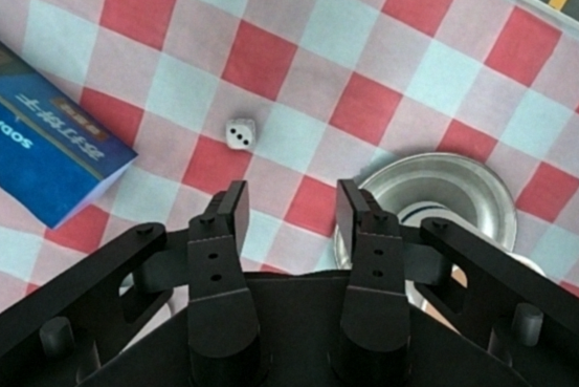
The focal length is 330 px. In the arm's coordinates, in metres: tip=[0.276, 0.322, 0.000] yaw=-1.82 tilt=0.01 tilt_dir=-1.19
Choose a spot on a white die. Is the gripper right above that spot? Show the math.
White die: at (245, 129)
Going straight down, the gripper lands at: (290, 151)
Error right in the image ~ -0.029 m
Error up in the image ~ 0.020 m
Image right, in the arm's axes = (cos(yaw), sin(yaw)) = (cos(-1.82), sin(-1.82)) = (-0.247, -0.969)
Image up, in the arm's axes = (-sin(yaw), cos(yaw)) = (0.969, -0.247)
Move = error right * image right + error up * image up = -0.029 * (-0.247, -0.969) + 0.020 * (0.969, -0.247) = (0.027, 0.023) m
New position = tip + move = (0.276, 0.322) + (0.027, 0.023) = (0.303, 0.345) m
Length of the move = sqrt(0.027**2 + 0.023**2) = 0.035 m
Lined up (within 0.02 m)? 0.035 >= 0.02, so no
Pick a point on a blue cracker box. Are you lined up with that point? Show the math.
Blue cracker box: at (58, 168)
Going straight down, the gripper lands at: (290, 151)
Error right in the image ~ -0.131 m
Error up in the image ~ 0.006 m (measured in the arm's xy plane; from this camera angle, the point appears below the landing spot)
Image right, in the arm's axes = (cos(yaw), sin(yaw)) = (cos(-1.82), sin(-1.82)) = (-0.247, -0.969)
Image up, in the arm's axes = (-sin(yaw), cos(yaw)) = (0.969, -0.247)
Move = error right * image right + error up * image up = -0.131 * (-0.247, -0.969) + 0.006 * (0.969, -0.247) = (0.038, 0.125) m
New position = tip + move = (0.276, 0.322) + (0.038, 0.125) = (0.314, 0.447) m
Length of the move = sqrt(0.038**2 + 0.125**2) = 0.131 m
Lined up (within 0.02 m)? 0.131 >= 0.02, so no
